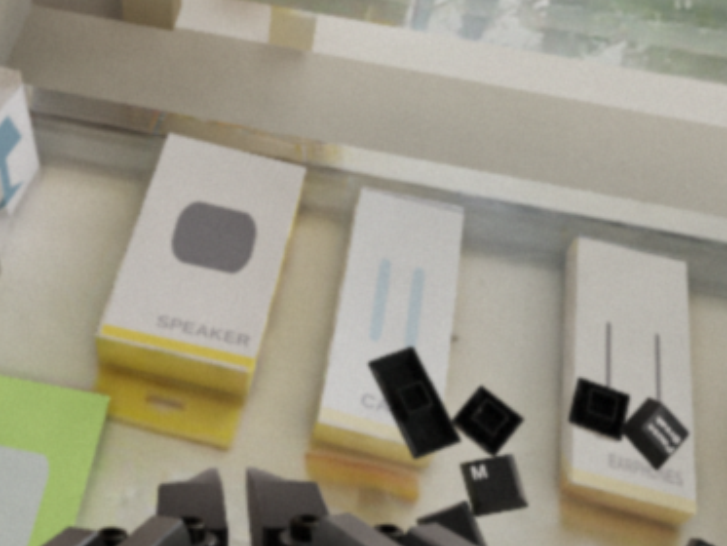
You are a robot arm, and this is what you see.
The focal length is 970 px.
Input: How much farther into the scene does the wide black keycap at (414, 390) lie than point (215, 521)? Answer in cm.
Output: 17.6
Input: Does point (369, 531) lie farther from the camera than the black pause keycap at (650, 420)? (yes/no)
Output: no
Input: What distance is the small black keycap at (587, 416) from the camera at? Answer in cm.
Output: 35.1
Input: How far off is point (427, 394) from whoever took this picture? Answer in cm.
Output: 34.2
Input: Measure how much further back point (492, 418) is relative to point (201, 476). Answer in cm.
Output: 14.3
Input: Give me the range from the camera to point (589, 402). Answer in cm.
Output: 35.1
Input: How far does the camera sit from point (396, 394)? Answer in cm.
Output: 34.3
